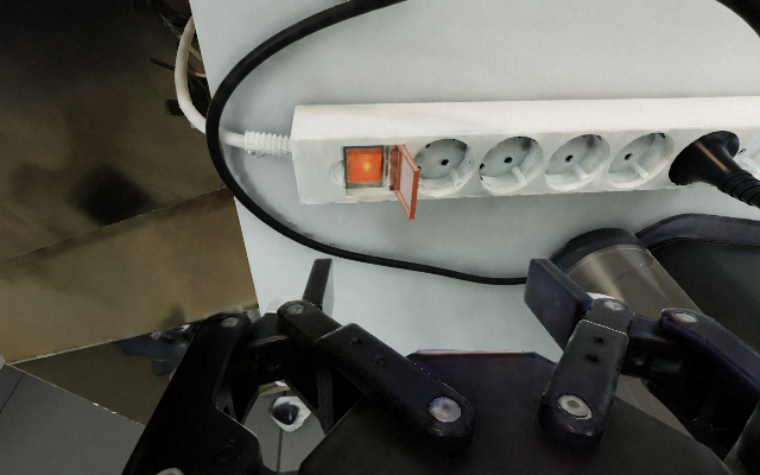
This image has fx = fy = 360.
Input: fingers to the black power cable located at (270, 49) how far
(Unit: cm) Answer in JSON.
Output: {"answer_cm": 13.3}
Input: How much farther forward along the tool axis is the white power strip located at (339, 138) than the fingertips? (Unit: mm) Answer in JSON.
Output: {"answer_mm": 45}
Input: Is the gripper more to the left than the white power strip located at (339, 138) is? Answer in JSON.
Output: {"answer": false}
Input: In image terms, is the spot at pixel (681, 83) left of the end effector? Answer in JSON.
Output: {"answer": false}
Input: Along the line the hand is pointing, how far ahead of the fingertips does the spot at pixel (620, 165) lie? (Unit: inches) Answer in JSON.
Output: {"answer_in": 3.5}
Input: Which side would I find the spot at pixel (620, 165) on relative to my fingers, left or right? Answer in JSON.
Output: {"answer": "right"}
